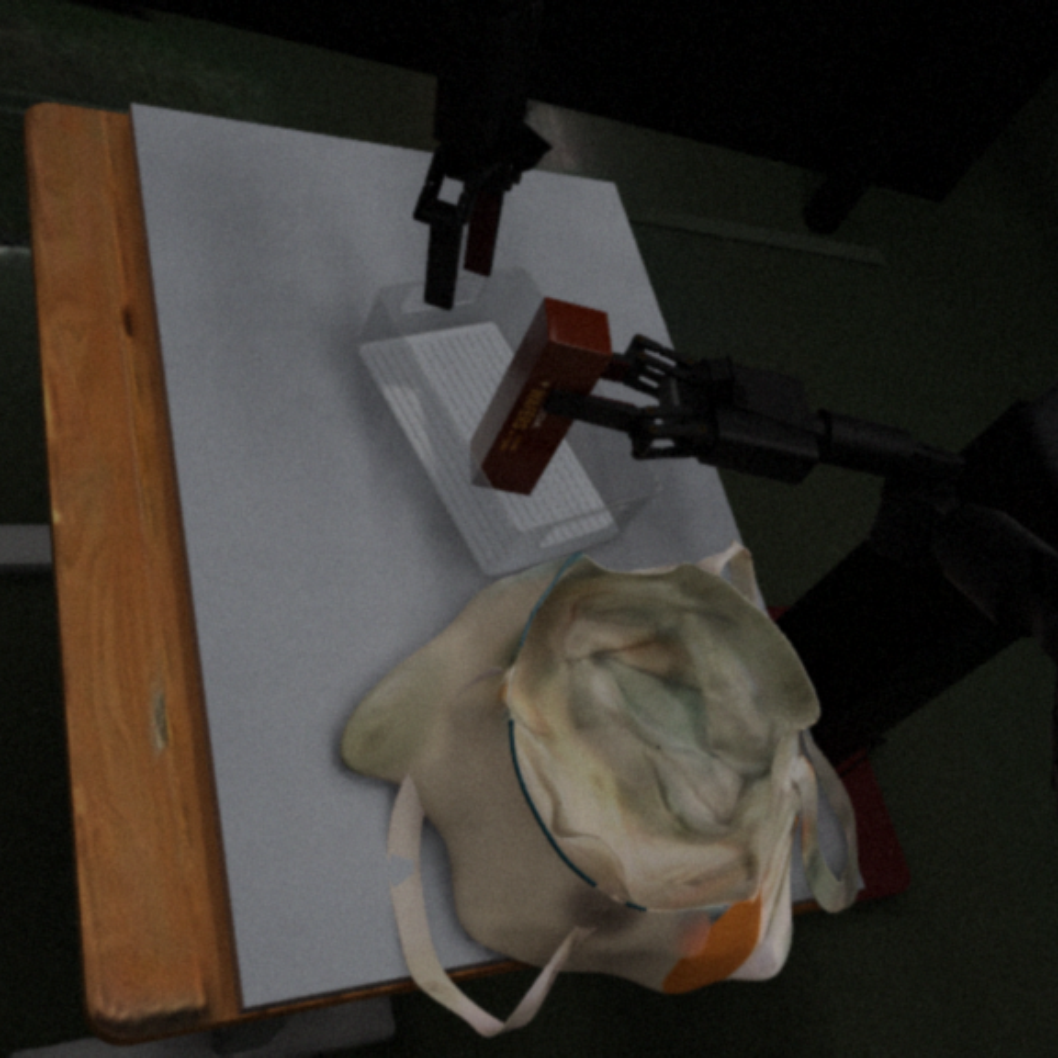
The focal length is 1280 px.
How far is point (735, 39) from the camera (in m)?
2.479
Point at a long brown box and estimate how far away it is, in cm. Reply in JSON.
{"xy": [517, 450], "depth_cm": 104.1}
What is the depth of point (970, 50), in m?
2.361
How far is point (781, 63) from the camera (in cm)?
255.9
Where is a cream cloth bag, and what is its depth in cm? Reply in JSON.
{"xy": [700, 904], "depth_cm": 89.3}
